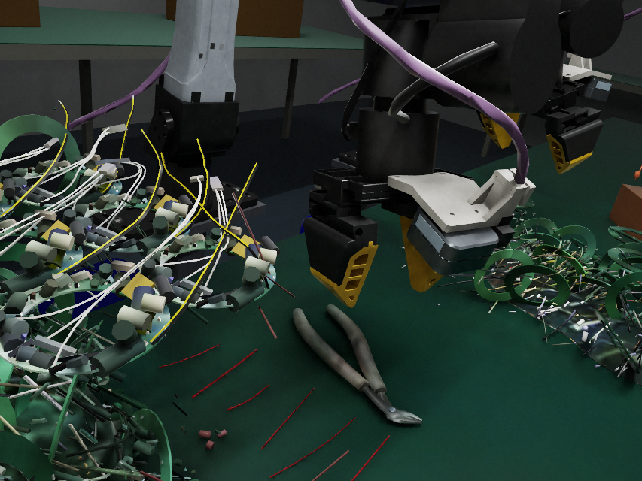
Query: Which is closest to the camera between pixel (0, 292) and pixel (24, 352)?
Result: pixel (24, 352)
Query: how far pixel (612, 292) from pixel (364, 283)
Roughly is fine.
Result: 0.26 m
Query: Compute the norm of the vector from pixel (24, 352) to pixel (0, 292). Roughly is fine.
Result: 0.05 m
